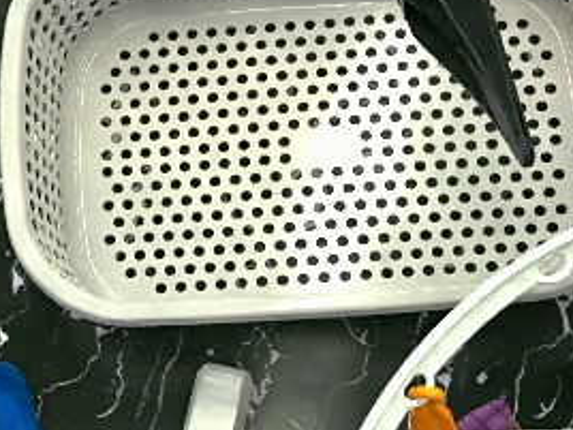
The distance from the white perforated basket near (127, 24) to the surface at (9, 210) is 176 mm.
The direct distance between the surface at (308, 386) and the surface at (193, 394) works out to 67 mm.
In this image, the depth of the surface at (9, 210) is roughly 1080 mm.
